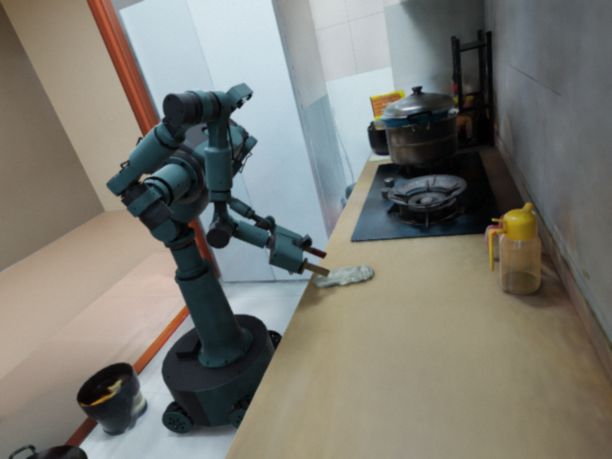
* **the spot at (x=523, y=6) depth:** 3.3 feet
* **sensor-to-grey burner ring at (x=437, y=181) distance:** 4.2 feet
* **the spot at (x=478, y=83) depth value:** 6.3 feet
* **closest to lens, the clear oil jug at (x=526, y=252) or the steel steamer pot at (x=406, y=145):** the clear oil jug
* **camera proximity the crumpled cloth at (x=335, y=275) vs the domed metal cover at (x=441, y=100):** the crumpled cloth
